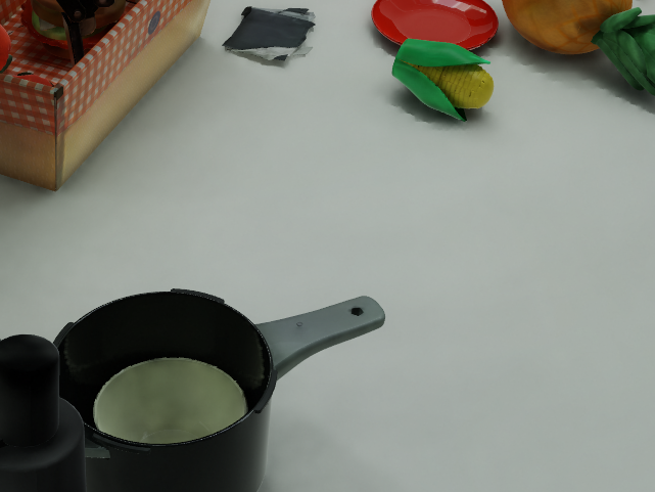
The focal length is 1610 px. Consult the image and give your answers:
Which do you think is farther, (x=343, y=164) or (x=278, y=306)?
(x=343, y=164)

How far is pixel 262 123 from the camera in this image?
3.709 feet

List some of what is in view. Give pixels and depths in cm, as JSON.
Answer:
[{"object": "toy corn", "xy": [421, 68], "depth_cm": 113.9}, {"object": "small red plate", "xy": [403, 14], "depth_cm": 125.2}]

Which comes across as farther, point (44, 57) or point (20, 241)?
point (44, 57)

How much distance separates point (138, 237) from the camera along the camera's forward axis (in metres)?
1.02

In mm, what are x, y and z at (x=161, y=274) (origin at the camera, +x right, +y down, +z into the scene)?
(-103, 18, 996)

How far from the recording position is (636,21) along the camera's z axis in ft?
3.83

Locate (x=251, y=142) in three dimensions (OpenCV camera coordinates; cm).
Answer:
(-5.2, -7.1, 111.2)

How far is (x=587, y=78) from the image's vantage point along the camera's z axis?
1.20 m

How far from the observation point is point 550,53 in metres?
1.23

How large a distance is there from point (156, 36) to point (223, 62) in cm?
8.9

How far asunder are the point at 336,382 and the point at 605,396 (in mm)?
157

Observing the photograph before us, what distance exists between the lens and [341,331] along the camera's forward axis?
85.3 cm

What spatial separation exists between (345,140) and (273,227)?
112 millimetres

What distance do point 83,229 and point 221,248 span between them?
0.294 feet

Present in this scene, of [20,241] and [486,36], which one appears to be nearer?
[20,241]

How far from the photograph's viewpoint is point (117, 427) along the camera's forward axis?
869 millimetres

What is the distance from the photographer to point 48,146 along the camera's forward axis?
1018 millimetres
